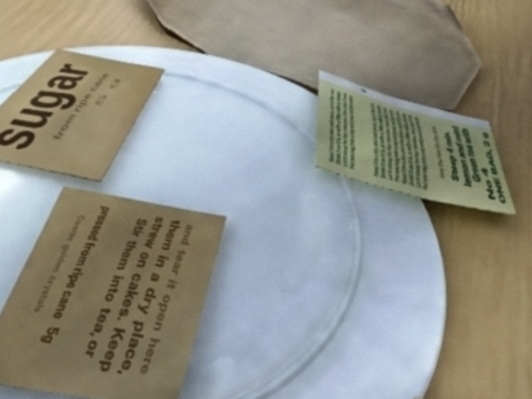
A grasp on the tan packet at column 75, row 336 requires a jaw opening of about 0.045 m.
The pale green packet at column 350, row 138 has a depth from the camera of 0.182 m.
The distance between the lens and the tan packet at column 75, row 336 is 0.127 m.
